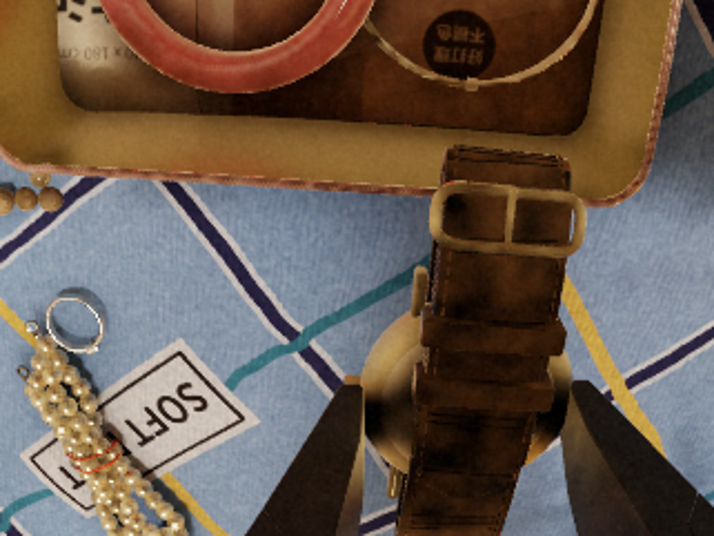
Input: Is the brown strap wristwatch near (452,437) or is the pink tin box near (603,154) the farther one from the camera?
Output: The pink tin box
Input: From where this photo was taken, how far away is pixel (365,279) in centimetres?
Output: 21.5 cm
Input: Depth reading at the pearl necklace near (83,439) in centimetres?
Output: 23.4 cm
